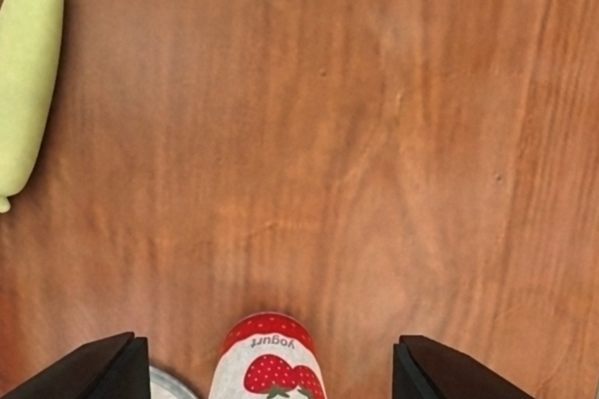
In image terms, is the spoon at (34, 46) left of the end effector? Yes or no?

yes

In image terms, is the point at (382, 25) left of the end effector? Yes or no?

no

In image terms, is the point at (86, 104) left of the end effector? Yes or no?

yes

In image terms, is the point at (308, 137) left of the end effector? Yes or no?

no

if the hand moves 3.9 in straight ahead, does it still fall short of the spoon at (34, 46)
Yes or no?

no

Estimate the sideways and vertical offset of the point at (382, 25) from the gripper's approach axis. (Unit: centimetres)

4.4 cm to the right / 9.8 cm up.

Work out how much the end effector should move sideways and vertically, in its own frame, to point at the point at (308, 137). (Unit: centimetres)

1.5 cm to the right / 5.3 cm up.

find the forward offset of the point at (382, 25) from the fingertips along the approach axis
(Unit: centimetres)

7.3 cm.

